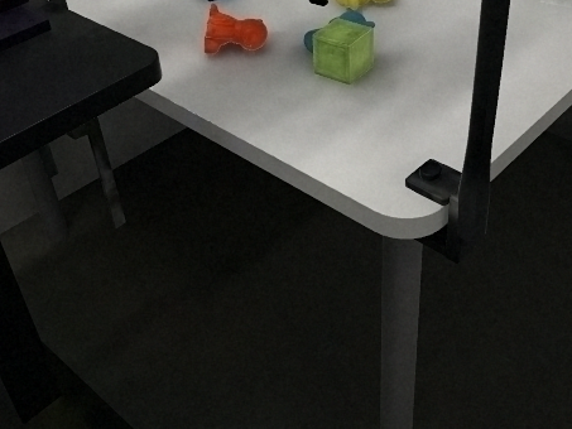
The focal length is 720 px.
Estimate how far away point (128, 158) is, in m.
1.98
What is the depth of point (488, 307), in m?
1.53
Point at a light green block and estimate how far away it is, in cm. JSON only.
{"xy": [347, 52], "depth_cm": 84.8}
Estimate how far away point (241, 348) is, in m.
1.46
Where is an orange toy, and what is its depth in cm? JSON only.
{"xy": [219, 29], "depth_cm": 92.0}
